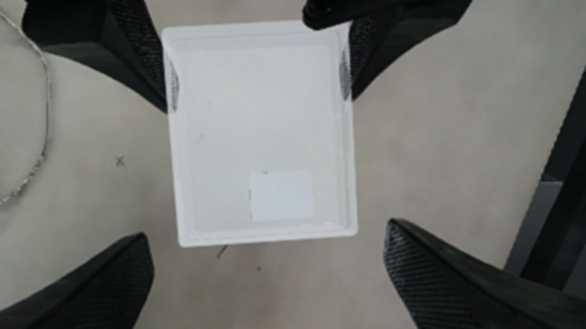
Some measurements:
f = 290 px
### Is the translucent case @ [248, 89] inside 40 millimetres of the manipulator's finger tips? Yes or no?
No.

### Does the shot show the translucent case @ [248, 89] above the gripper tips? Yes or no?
Yes.

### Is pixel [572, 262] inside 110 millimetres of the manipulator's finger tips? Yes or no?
No.

